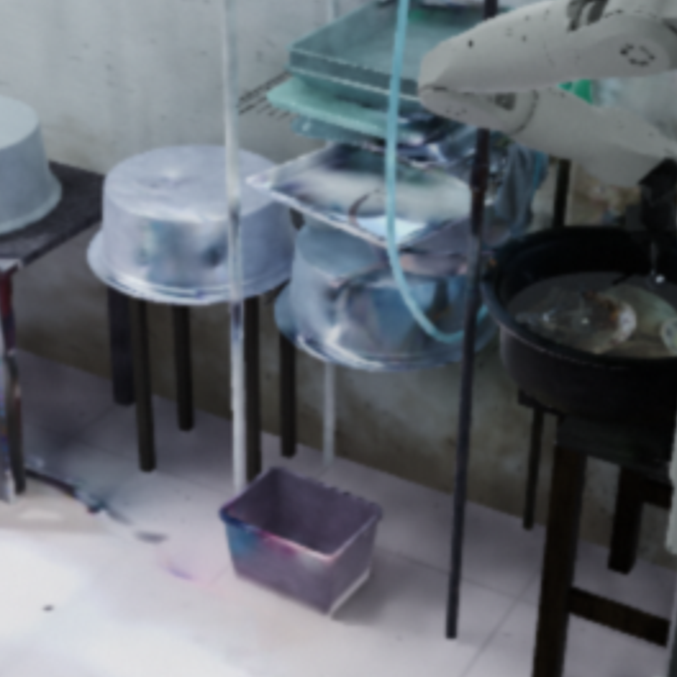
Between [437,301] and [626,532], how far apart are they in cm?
75.8

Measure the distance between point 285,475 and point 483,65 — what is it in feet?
4.87

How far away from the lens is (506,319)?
2.64 metres

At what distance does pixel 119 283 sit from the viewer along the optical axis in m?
3.22

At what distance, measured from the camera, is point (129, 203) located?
3175 mm

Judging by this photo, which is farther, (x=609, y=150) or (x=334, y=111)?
(x=334, y=111)

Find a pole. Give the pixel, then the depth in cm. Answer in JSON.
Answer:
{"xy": [452, 614], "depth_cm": 316.1}

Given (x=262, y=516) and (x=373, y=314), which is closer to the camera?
(x=373, y=314)

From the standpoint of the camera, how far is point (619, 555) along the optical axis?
3.36 meters

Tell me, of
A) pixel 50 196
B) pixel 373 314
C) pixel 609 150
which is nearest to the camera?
pixel 609 150

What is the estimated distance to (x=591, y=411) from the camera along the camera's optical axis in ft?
8.65

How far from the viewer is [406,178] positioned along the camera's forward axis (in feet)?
10.32

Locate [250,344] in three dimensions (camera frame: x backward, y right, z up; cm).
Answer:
(-338.6, -19.3, -1.4)

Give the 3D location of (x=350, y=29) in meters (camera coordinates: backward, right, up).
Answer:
(-2.868, 0.022, 0.576)

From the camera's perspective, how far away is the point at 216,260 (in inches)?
124.19

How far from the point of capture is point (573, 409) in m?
2.65

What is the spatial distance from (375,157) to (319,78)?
0.56 m

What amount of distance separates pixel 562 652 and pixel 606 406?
661 millimetres
